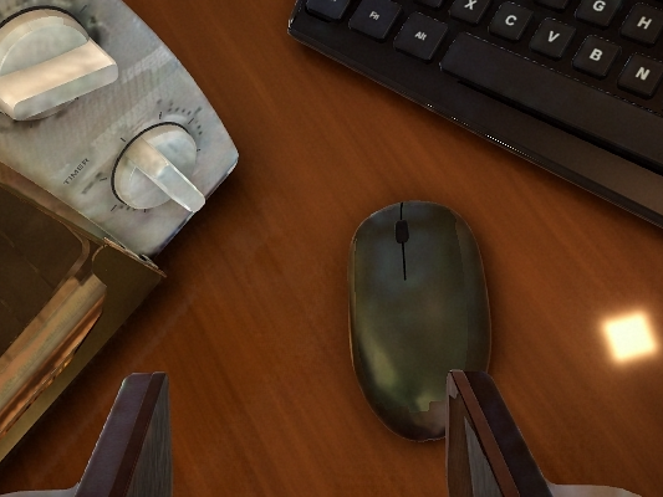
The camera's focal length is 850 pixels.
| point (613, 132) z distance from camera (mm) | 324 |
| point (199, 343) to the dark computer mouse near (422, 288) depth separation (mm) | 51 |
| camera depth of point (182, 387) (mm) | 363 |
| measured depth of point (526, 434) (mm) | 315 |
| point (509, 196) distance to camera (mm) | 346 |
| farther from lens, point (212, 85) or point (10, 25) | point (212, 85) |
